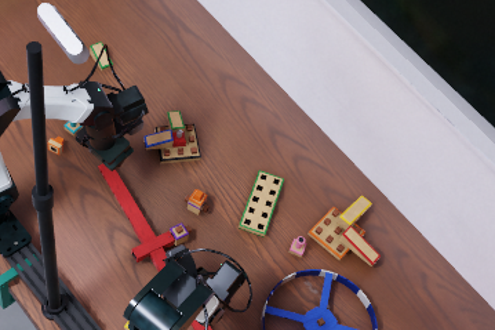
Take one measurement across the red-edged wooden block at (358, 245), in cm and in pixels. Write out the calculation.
Real span ≈ 9.6 cm
Opposite edges: (344, 231), (374, 262)
Span in the image = √((374 - 344)² + (262 - 231)²) = 43 px
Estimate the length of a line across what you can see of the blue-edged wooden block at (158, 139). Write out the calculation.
Real span ≈ 6.8 cm
Opposite edges: (144, 141), (173, 138)
Span in the image = √((173 - 144)² + (141 - 138)²) = 29 px
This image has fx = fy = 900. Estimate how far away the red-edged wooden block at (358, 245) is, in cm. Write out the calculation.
Depth = focal length × real span / span in the image = 900 × 9.6 / 43 = 200.9 cm
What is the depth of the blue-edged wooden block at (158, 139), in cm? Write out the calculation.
Depth = focal length × real span / span in the image = 900 × 6.8 / 29 = 211.0 cm
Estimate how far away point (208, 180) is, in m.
2.117
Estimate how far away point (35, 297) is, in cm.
186.5
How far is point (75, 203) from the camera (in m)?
2.023
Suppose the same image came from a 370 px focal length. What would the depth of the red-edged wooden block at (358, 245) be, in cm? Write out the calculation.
Depth = focal length × real span / span in the image = 370 × 9.6 / 43 = 82.6 cm
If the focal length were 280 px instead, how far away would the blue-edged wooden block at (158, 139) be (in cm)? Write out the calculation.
Depth = focal length × real span / span in the image = 280 × 6.8 / 29 = 65.7 cm
